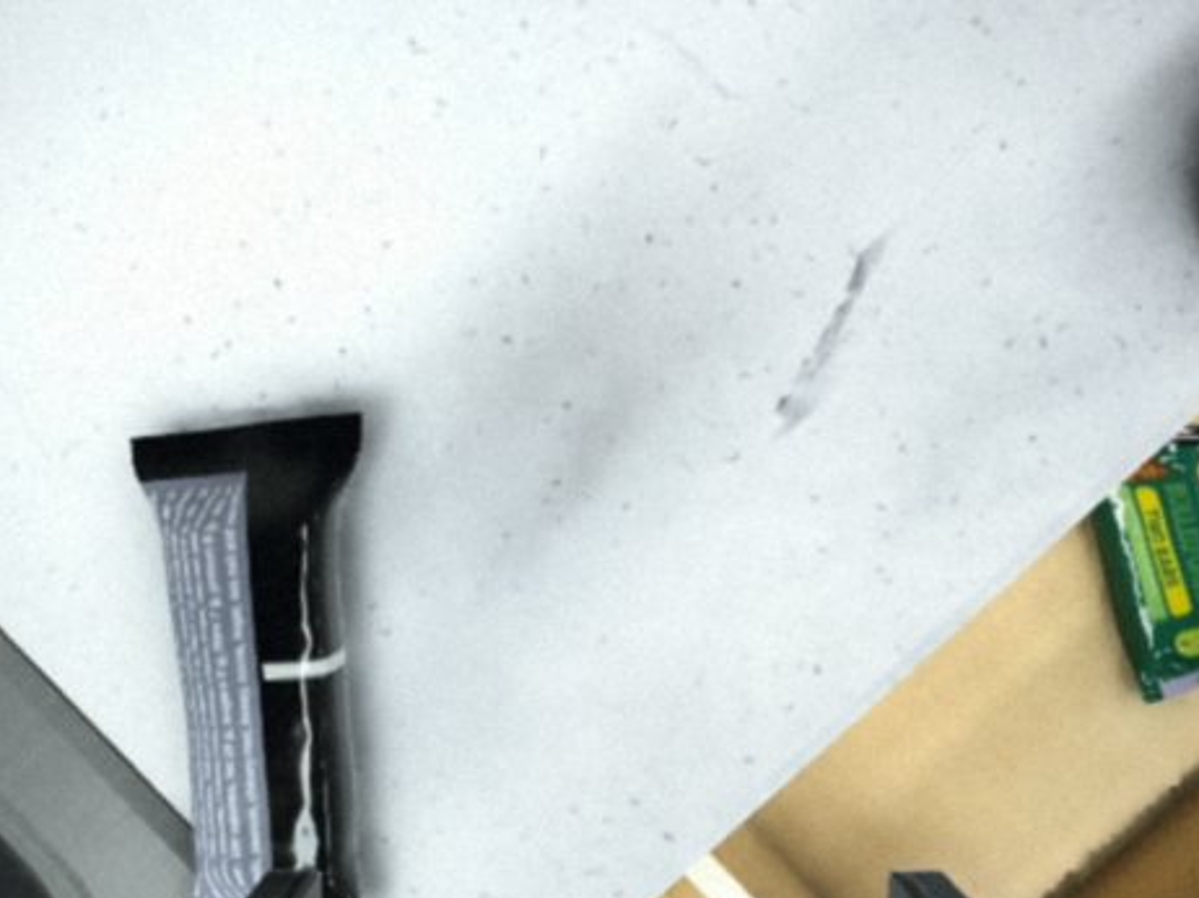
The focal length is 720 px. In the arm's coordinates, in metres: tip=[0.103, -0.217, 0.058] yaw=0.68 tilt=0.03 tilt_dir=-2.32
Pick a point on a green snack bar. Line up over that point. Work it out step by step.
Green snack bar: pixel (1169, 512)
Where the gripper would land: (604, 718)
Gap right in the picture ~ 0.245 m
Gap up in the picture ~ 0.050 m
Picture right, in the arm's axes = (cos(yaw), sin(yaw)) = (cos(0.68), sin(0.68)) = (0.778, 0.629)
Picture up, in the arm's axes = (-sin(yaw), cos(yaw)) = (-0.629, 0.778)
Move = gap right * picture right + gap up * picture up = 0.245 * (0.778, 0.629) + 0.050 * (-0.629, 0.778) = (0.159, 0.193) m
New position = tip + move = (0.103, -0.217) + (0.159, 0.193) = (0.262, -0.024) m
Length of the move = sqrt(0.159**2 + 0.193**2) = 0.250 m
Lined up before the move (within 0.02 m)? 0.250 >= 0.02, so no
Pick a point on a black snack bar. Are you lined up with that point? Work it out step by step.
Black snack bar: pixel (268, 559)
Where the gripper would land: (604, 718)
Gap right in the picture ~ -0.081 m
Gap up in the picture ~ 0.045 m
Picture right, in the arm's axes = (cos(yaw), sin(yaw)) = (cos(0.68), sin(0.68)) = (0.778, 0.629)
Picture up, in the arm's axes = (-sin(yaw), cos(yaw)) = (-0.629, 0.778)
Move = gap right * picture right + gap up * picture up = -0.081 * (0.778, 0.629) + 0.045 * (-0.629, 0.778) = (-0.091, -0.016) m
New position = tip + move = (0.103, -0.217) + (-0.091, -0.016) = (0.012, -0.233) m
Length of the move = sqrt((-0.091)**2 + (-0.016)**2) = 0.092 m
Lined up (within 0.02 m)? 0.092 >= 0.02, so no
